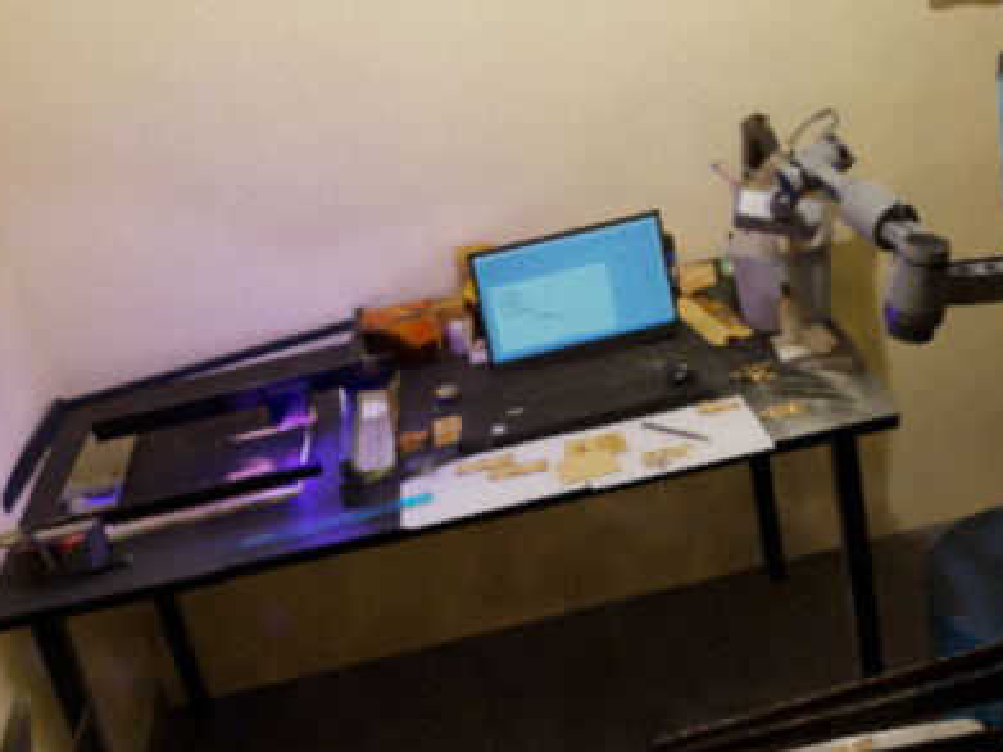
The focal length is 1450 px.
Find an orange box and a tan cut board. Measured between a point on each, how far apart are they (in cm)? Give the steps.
Orange box: at (404, 324), depth ≈ 280.3 cm
Tan cut board: at (699, 314), depth ≈ 280.7 cm
Gap across the image ≈ 57.1 cm
Depth gap = 280.7 − 280.3 = 0.4 cm
Total distance = √(gap across the image² + depth gap²) = √(57.1² + 0.4²) = 57.1 cm
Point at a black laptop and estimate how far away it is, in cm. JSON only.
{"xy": [534, 304], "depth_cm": 266.6}
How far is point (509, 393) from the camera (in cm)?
259.5
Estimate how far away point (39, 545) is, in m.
2.27
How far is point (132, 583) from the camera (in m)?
2.26
